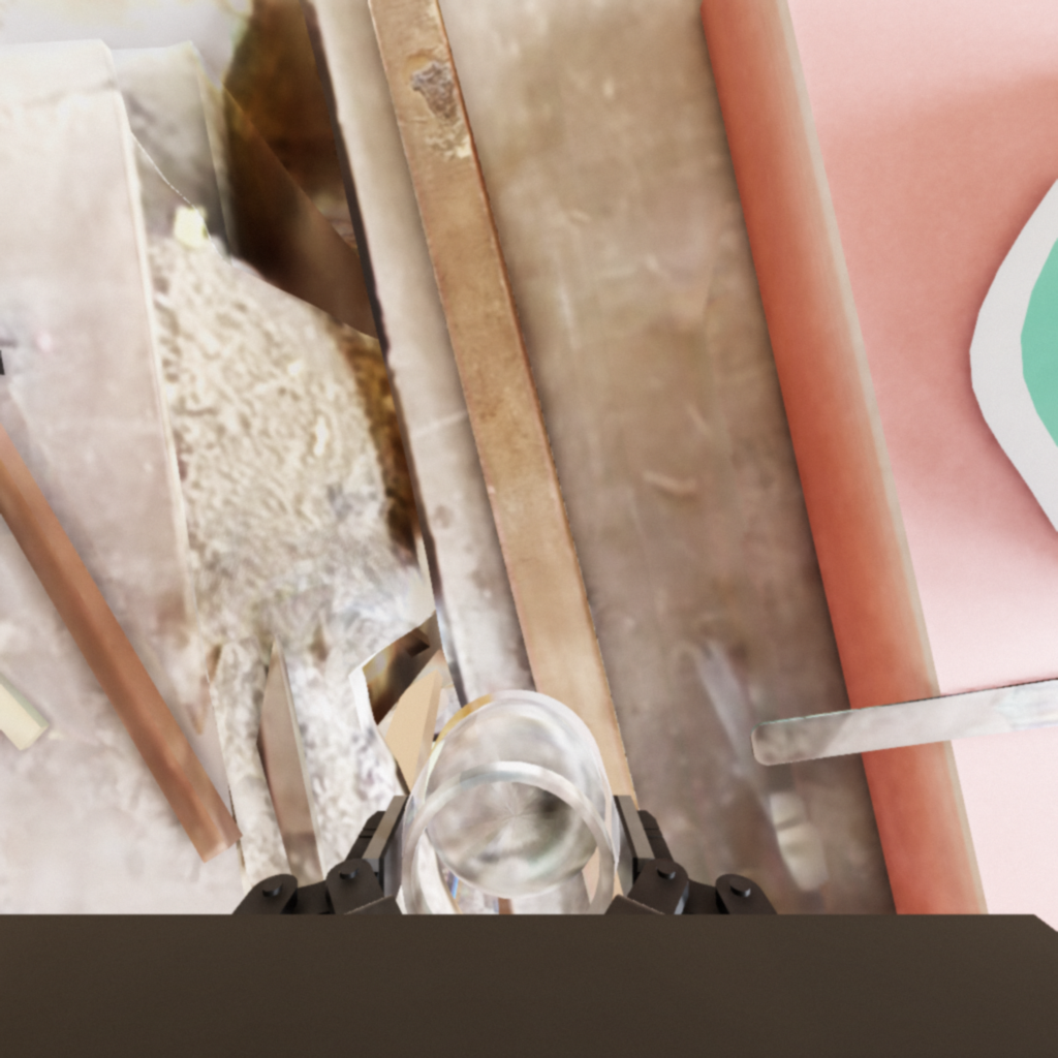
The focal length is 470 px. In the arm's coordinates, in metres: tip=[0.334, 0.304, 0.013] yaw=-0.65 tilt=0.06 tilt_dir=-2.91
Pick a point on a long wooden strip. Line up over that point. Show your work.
Long wooden strip: pixel (492, 376)
Where the gripper would land: (517, 776)
Offset right in the picture ≈ -0.020 m
Offset up in the picture ≈ 0.198 m
Picture right, in the arm's axes = (cos(yaw), sin(yaw)) = (cos(-0.65), sin(-0.65)) = (0.796, -0.605)
Picture up, in the arm's axes = (-sin(yaw), cos(yaw)) = (0.605, 0.796)
Move = offset right × picture right + offset up × picture up = -0.020 × (0.796, -0.605) + 0.198 × (0.605, 0.796) = (0.104, 0.170) m
New position = tip + move = (0.334, 0.304) + (0.104, 0.170) = (0.438, 0.474) m
Length of the move = √(0.104² + 0.170²) = 0.199 m
Lined up already (within 0.02 m)? 0.199 ≥ 0.02, so no
